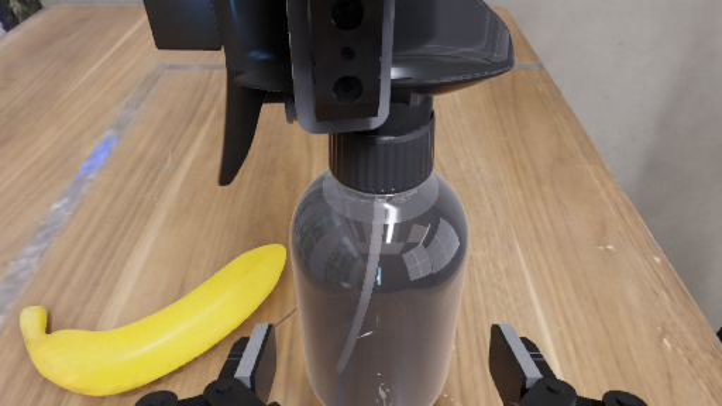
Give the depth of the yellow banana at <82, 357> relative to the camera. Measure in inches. 10.4
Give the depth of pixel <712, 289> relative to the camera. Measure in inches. 47.8
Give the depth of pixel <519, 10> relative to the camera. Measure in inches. 30.9
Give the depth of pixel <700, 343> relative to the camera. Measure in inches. 12.1
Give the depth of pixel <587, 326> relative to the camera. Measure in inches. 12.5
